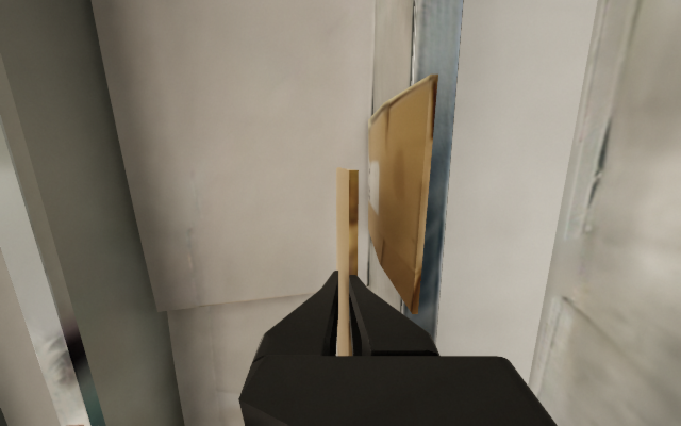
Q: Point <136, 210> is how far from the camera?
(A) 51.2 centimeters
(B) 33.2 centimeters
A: B
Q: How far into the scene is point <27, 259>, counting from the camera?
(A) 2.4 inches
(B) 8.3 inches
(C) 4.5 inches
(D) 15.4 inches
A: B
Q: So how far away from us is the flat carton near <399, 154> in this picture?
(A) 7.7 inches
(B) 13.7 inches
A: A
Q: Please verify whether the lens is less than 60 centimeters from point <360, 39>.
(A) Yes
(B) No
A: A
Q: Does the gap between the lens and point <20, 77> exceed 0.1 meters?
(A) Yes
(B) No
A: A
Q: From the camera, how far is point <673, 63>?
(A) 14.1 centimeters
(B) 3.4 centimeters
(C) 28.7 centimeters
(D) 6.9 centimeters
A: C
